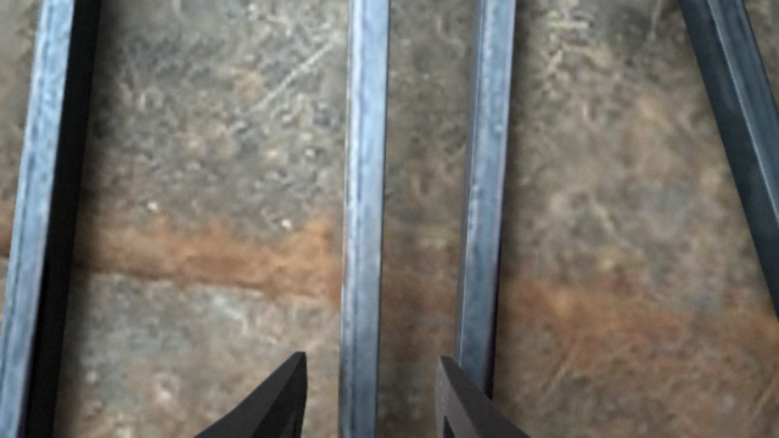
Q: in the tool frame, how should the end effector translate to align with the grey metal bar @ (373, 56)?
1) right: 0.1 cm / down: 7.9 cm 2) right: 0.1 cm / up: 7.9 cm
2
Q: in the tool frame, how should the end effector translate to align with point (26, 170)?
1) left: 10.3 cm / down: 4.8 cm 2) right: 10.3 cm / up: 4.8 cm 3) right: 10.3 cm / down: 4.8 cm 4) left: 10.3 cm / up: 4.8 cm
4
Q: in the tool frame, how should the end effector translate to align with point (470, 86)?
1) left: 3.2 cm / down: 7.0 cm 2) left: 3.2 cm / up: 7.0 cm 3) right: 3.2 cm / up: 7.0 cm 4) right: 3.2 cm / down: 7.0 cm
3
Q: in the tool frame, how should the end effector translate to align with point (77, 201)?
1) right: 9.5 cm / up: 3.6 cm 2) right: 9.5 cm / down: 3.6 cm 3) left: 9.5 cm / down: 3.6 cm 4) left: 9.5 cm / up: 3.6 cm
4
